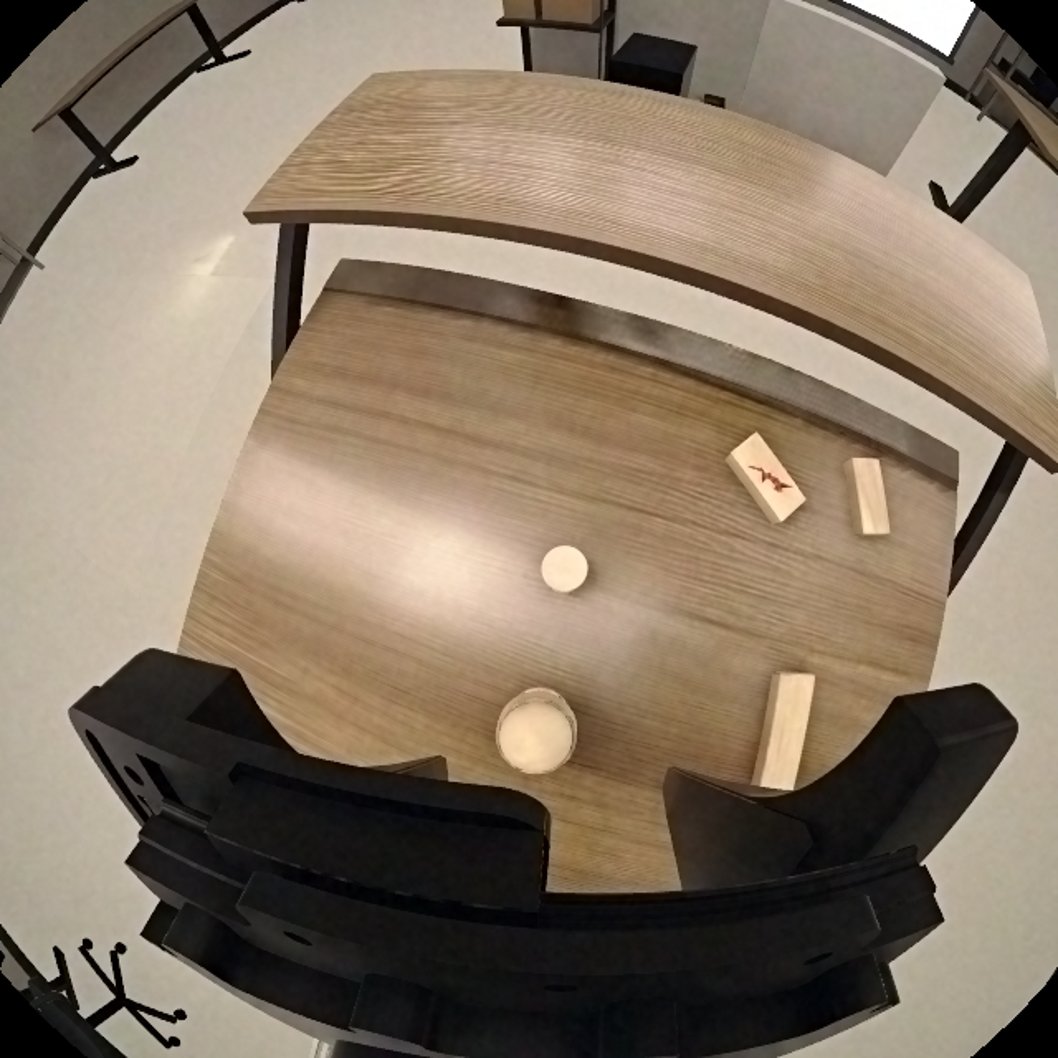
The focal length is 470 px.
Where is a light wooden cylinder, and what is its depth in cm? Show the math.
Pixel: (564, 576)
Edge pixels: (552, 550), (577, 588)
Apparent span = sqrt((577 - 552)^2 + (588 - 550)^2) = 45 px
Real span: about 2.8 cm
Distance = focal length * real span / apparent span = 470 * 2.8 / 45 = 29.2 cm
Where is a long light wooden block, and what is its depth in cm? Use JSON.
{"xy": [782, 749], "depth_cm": 27.9}
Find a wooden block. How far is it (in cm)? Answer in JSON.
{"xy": [762, 467], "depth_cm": 31.4}
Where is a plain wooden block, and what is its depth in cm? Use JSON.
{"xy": [875, 519], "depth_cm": 30.2}
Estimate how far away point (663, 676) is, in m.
0.31
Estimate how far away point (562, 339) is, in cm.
35.6
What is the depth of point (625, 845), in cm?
28.8
